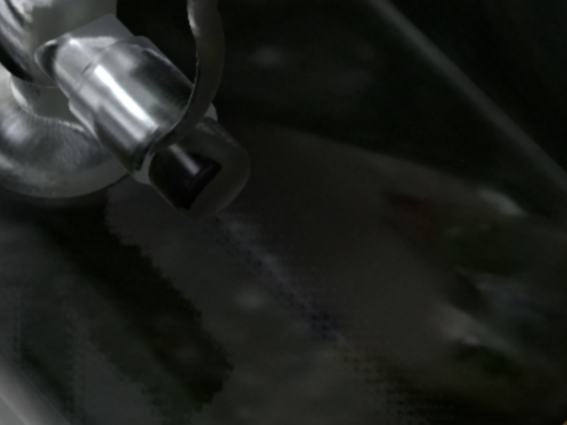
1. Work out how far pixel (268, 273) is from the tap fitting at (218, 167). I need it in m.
0.058
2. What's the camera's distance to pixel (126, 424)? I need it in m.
0.872
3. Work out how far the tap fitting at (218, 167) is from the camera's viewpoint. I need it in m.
0.848
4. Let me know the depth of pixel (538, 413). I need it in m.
0.881
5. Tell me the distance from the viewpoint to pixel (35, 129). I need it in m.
0.904
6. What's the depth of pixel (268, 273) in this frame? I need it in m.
0.899
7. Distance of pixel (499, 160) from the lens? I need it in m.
0.923
